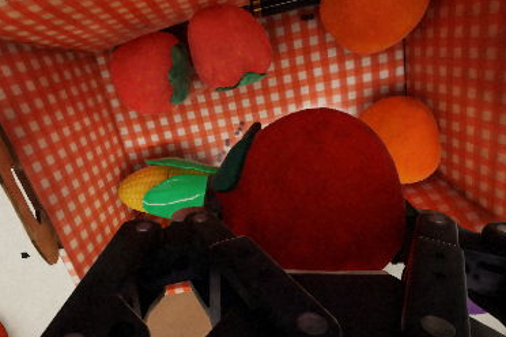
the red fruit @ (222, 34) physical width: 4.7 cm
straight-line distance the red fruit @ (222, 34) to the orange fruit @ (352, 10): 7.1 cm
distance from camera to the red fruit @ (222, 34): 20.8 cm
